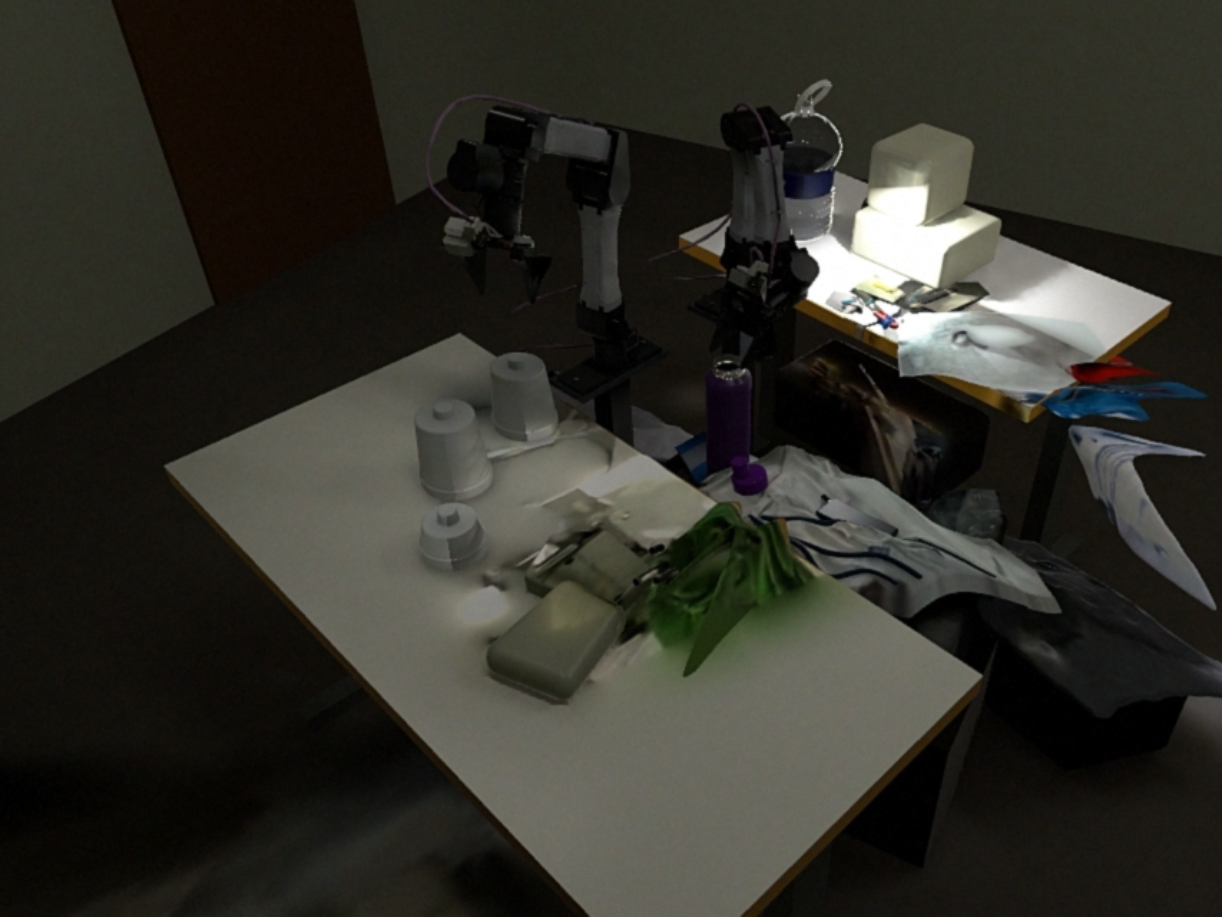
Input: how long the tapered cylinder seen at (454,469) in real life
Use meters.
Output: 0.17 m
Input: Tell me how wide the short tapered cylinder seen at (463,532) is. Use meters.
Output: 0.10 m
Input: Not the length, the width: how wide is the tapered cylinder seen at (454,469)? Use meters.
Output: 0.11 m
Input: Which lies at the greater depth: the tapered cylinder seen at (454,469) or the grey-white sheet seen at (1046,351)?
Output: The grey-white sheet
